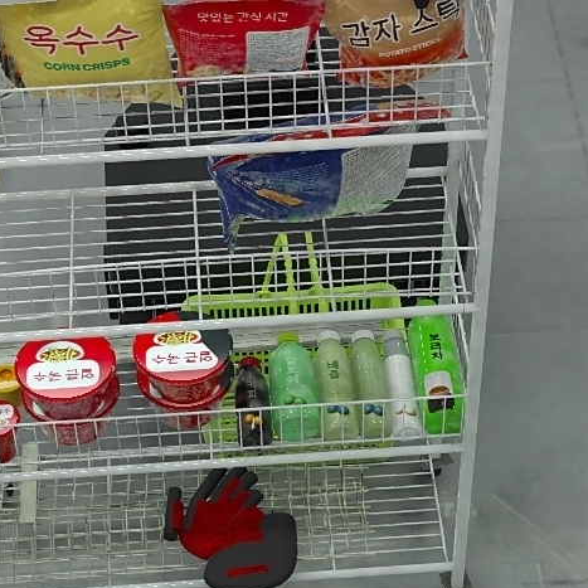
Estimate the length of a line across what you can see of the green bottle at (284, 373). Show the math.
Physical span ≈ 6.3 cm
Edges: (268, 375), (314, 371)
Span in the image = √((314 − 268)² + (375 − 371)²) = 46 px
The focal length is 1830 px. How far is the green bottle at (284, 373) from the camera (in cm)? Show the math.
Distance from the camera = focal length × physical span ÷ span in the image = 1830 × 6.3 ÷ 46 = 250.6 cm
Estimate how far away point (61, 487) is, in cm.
287.7
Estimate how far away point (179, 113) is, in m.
3.138
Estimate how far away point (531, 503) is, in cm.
284.6
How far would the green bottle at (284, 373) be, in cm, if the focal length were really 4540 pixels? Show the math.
Distance from the camera = focal length × physical span ÷ span in the image = 4540 × 6.3 ÷ 46 = 621.8 cm
